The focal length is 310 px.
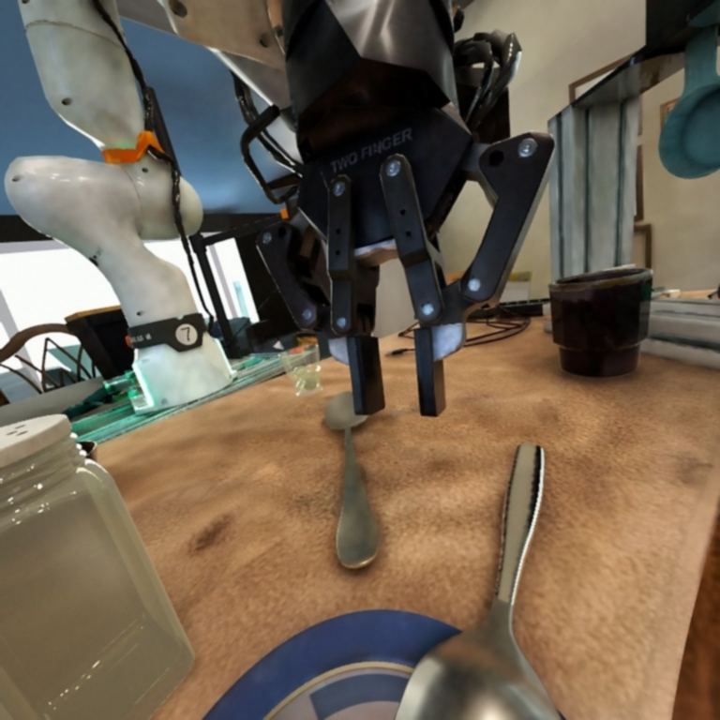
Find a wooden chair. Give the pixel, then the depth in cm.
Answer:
(22,335), 114.7 cm

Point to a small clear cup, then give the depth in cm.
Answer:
(307, 377), 38.3 cm

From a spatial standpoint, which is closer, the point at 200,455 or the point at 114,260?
the point at 200,455

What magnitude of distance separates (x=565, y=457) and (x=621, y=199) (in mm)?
361

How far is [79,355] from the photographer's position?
1287 millimetres

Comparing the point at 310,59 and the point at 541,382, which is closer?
the point at 310,59

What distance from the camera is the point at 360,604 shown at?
0.419 feet

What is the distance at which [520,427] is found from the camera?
0.749 feet

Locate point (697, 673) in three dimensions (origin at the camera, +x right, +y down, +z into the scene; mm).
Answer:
(100, 93, 91)

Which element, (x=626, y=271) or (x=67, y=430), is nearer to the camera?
(x=67, y=430)

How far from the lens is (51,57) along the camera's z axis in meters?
0.387

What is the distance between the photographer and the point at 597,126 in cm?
34.2

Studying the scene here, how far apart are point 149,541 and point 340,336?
17.9 cm

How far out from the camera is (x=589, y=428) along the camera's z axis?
0.210 m

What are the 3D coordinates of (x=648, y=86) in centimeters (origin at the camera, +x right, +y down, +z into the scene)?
(30.1, -28.5, 32.0)

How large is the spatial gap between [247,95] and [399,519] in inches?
14.39

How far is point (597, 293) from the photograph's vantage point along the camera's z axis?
0.825 feet

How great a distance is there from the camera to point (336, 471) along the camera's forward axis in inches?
8.77

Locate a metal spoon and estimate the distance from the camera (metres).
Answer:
(461,675), 0.072 metres

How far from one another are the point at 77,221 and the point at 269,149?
34.5 centimetres

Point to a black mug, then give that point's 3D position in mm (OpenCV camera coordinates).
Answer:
[593, 313], at (196, -39, 257)
